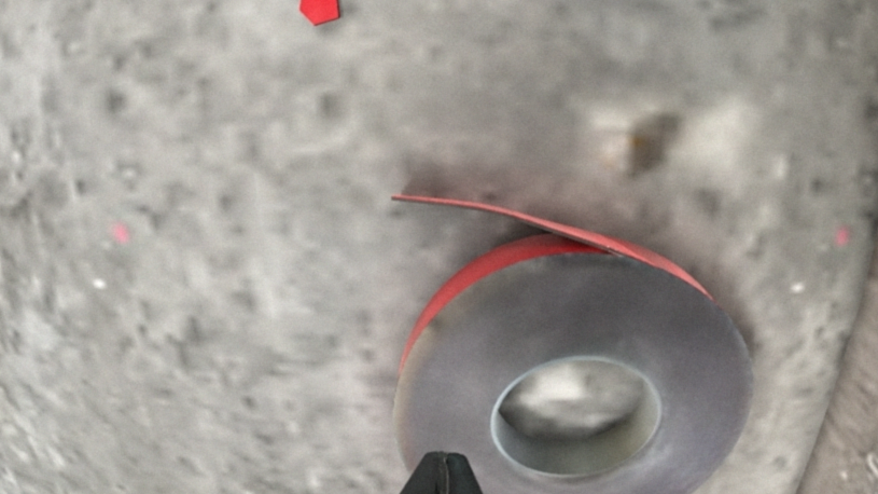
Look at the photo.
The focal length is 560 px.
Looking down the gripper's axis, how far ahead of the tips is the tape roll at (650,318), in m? 0.031 metres or so.
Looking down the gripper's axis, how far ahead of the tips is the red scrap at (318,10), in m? 0.045 metres or so.
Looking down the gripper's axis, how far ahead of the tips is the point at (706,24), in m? 0.046 metres or so.
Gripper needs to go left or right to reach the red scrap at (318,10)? Should be left.
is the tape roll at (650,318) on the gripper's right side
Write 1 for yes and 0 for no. 1
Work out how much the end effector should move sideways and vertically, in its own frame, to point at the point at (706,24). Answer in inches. The in-plane displacement from the gripper axis to the point at (706,24) amounts to 2.3 inches to the right and 3.1 inches up.
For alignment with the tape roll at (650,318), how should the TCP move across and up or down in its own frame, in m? Shift 0.045 metres to the right and 0.016 metres up.
